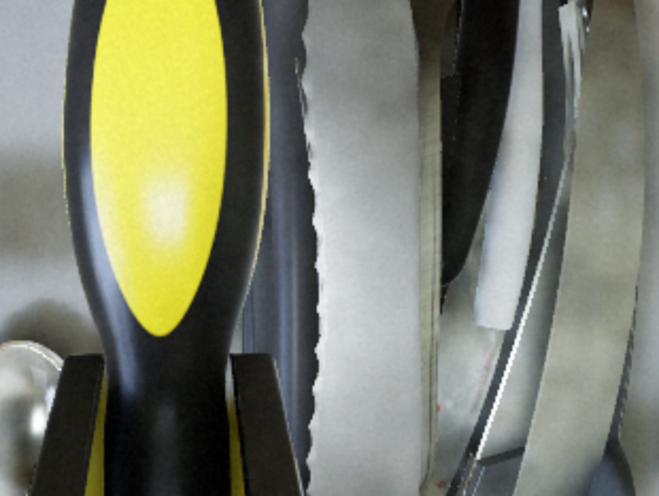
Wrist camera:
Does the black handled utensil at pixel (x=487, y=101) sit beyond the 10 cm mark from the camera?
Yep.
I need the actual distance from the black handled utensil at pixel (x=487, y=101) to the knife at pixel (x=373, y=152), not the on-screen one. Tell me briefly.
Roughly 4.7 cm in a straight line.
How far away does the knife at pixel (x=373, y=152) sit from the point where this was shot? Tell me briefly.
Maybe 13.2 cm.
